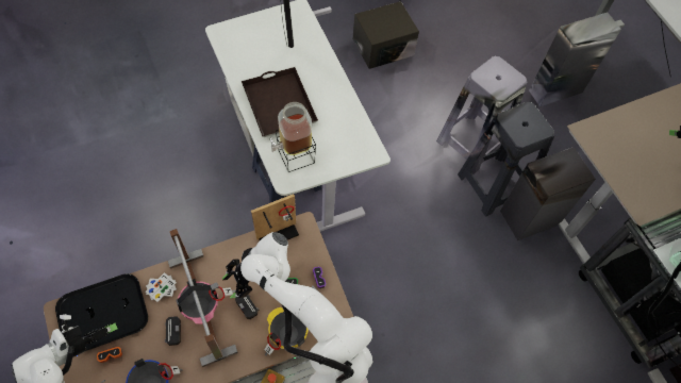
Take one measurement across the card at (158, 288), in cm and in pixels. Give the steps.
True size ~ 10.9 cm
Edge pixels: (151, 296), (170, 277)
Size in the image = sqrt((170 - 151)**2 + (296 - 277)**2) = 27 px
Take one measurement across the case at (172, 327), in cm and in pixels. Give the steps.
True size ~ 11.7 cm
Edge pixels: (172, 317), (172, 345)
Size in the image = 345 - 317 = 28 px
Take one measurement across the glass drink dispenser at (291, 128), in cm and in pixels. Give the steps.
True size ~ 14.5 cm
Edge pixels: (278, 128), (311, 128)
Size in the image = 311 - 278 = 33 px
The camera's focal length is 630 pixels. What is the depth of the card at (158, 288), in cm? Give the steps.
Depth = focal length * true size / size in the image = 630 * 10.9 / 27 = 254.3 cm
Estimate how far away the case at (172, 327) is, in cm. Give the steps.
Depth = focal length * true size / size in the image = 630 * 11.7 / 28 = 263.2 cm
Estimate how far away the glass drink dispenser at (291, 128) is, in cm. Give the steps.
Depth = focal length * true size / size in the image = 630 * 14.5 / 33 = 276.8 cm
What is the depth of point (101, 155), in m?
3.993
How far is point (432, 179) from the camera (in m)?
4.006
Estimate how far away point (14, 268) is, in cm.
361.2
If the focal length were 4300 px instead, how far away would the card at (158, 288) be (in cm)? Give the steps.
Depth = focal length * true size / size in the image = 4300 * 10.9 / 27 = 1735.9 cm
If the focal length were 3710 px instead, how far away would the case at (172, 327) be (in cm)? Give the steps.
Depth = focal length * true size / size in the image = 3710 * 11.7 / 28 = 1550.2 cm
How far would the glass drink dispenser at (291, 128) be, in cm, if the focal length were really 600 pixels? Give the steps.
Depth = focal length * true size / size in the image = 600 * 14.5 / 33 = 263.6 cm
